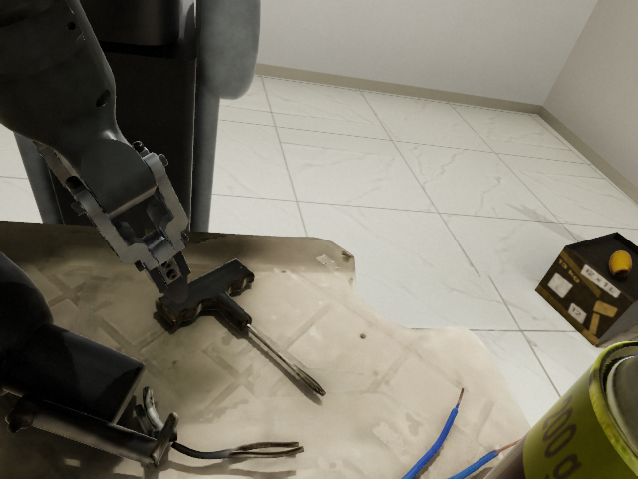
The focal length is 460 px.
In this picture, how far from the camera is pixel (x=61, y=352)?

around 270 mm

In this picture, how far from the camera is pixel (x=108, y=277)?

around 389 mm

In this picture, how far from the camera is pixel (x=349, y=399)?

around 345 mm

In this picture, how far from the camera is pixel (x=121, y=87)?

around 445 mm

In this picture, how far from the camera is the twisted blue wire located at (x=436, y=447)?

around 317 mm

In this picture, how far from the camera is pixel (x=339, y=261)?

around 463 mm

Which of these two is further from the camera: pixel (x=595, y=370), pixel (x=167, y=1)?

pixel (x=167, y=1)

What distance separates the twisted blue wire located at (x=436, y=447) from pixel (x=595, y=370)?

around 222 mm

